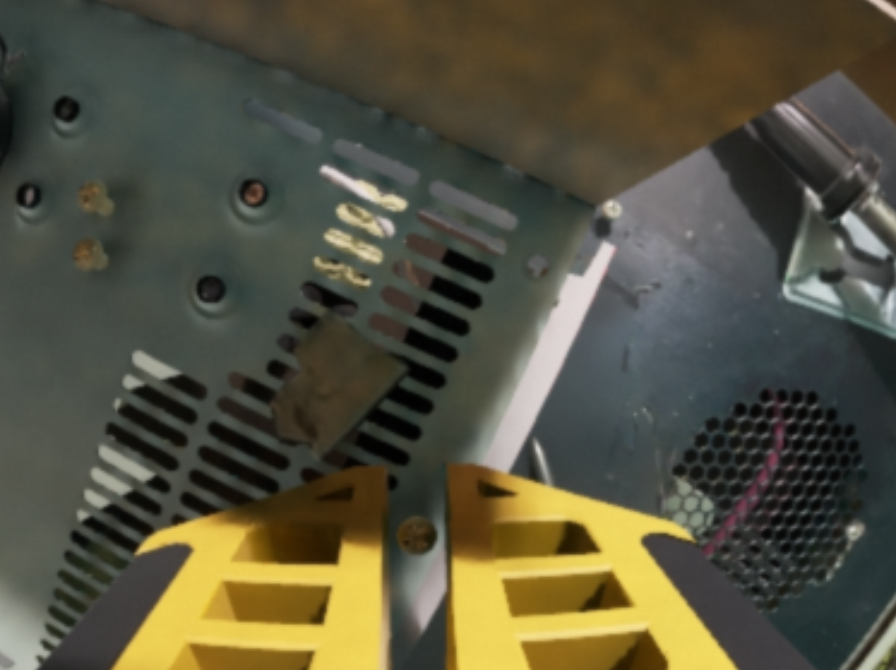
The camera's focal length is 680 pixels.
Distance of the small flat scrap @ (332, 399) from the lens?
A) 19 cm
B) 11 cm
B
narrower than 3.6 cm, the small flat scrap @ (332, 399)?
A) No
B) Yes
B
Where along the depth axis is the soldering iron @ (793, 135), counting from the camera?
A) 8 cm
B) 17 cm
B
